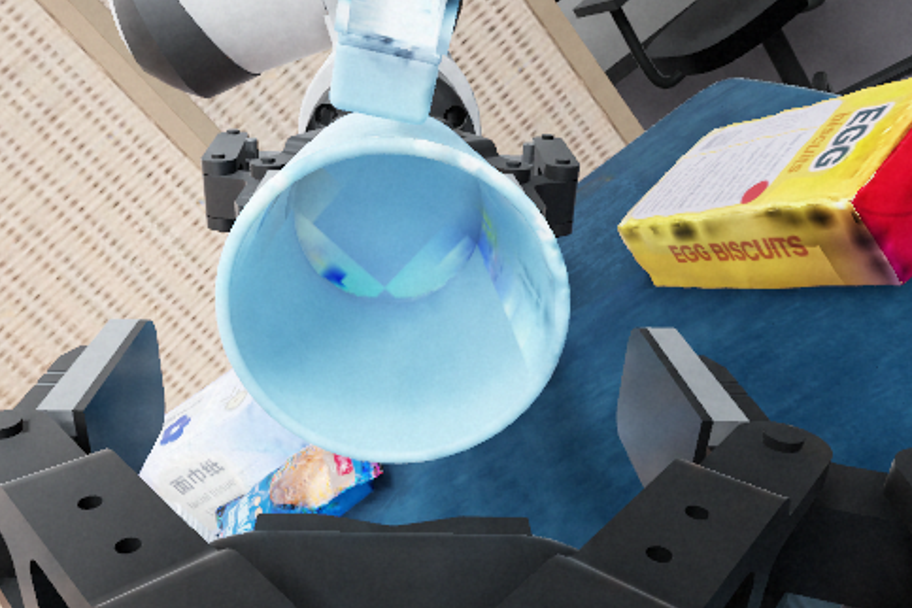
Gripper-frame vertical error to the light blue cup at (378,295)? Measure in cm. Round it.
down: 3 centimeters
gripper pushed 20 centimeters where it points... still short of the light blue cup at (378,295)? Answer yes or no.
no
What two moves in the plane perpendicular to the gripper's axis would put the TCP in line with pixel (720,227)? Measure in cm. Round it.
right: 18 centimeters, then down: 6 centimeters
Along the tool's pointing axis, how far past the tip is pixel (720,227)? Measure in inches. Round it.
12 inches
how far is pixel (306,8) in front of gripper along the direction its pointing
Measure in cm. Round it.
32 centimeters
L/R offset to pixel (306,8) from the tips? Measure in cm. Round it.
left: 4 centimeters
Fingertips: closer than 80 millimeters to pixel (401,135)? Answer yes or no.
yes
